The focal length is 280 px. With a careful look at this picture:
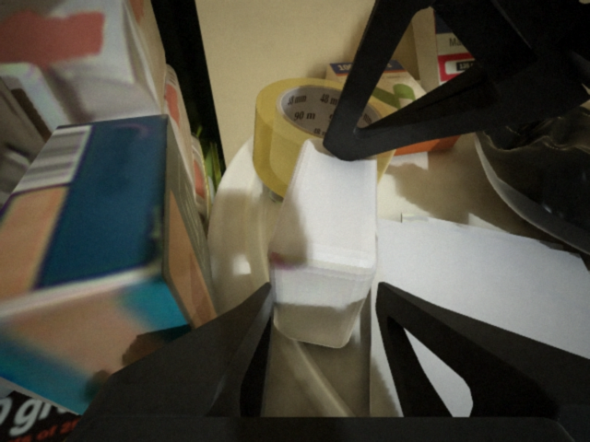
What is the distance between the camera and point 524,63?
7.5cm

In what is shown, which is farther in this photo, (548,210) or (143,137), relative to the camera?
(548,210)

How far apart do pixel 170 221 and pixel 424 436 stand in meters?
0.068

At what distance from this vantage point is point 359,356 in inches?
5.54

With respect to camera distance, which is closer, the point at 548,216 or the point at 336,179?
the point at 336,179

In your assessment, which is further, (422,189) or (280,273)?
(422,189)

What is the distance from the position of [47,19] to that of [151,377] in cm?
13.5

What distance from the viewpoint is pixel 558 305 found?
5.98 inches

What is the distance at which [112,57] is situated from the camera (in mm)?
118

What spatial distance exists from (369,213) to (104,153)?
0.302ft

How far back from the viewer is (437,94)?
109mm

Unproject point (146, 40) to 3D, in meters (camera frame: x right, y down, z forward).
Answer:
(-0.074, -0.090, 0.141)

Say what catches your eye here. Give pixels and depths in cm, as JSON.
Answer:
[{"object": "white box", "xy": [329, 228], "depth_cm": 10.0}]

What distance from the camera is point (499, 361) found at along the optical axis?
0.052m

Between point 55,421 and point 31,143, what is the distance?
0.117m

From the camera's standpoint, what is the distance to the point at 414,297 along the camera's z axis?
93 millimetres

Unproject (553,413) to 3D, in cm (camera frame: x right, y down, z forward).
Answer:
(3.8, 2.8, 4.2)

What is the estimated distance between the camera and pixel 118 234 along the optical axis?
65 mm
